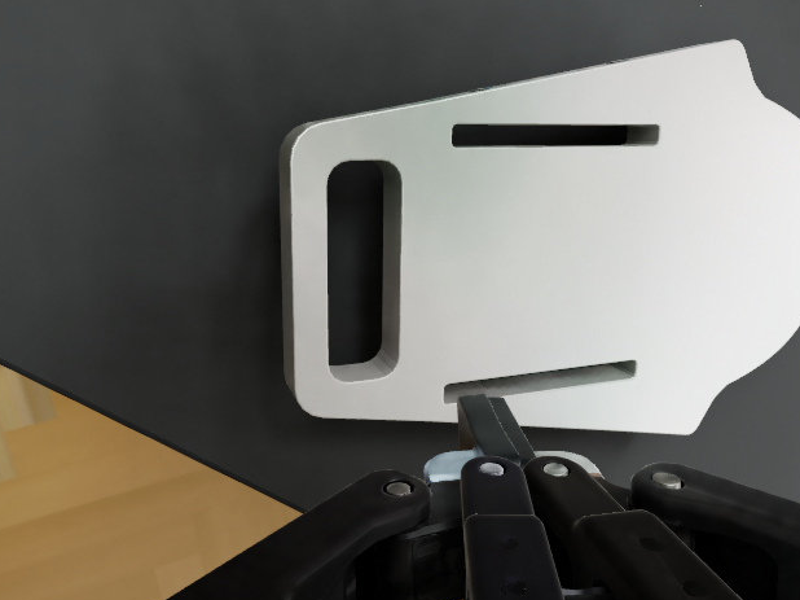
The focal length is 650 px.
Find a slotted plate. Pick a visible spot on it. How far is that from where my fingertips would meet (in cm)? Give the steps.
Where the fingertips would meet: at (479, 432), depth ≈ 16.8 cm
Slotted plate: at (747, 185), depth ≈ 30.6 cm
Forward = object depth - fingertip depth = 30.6 - 16.8 = 13.8 cm
Right of the fingertips ≈ 15.3 cm
Down from the fingertips ≈ -8.3 cm
Total distance = √(forward² + right² + down²) = √(13.8² + 15.3² + (-8.3)²) = 22.2 cm
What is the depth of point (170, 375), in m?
0.285
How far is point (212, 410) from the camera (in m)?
0.295
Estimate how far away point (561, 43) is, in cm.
31.1
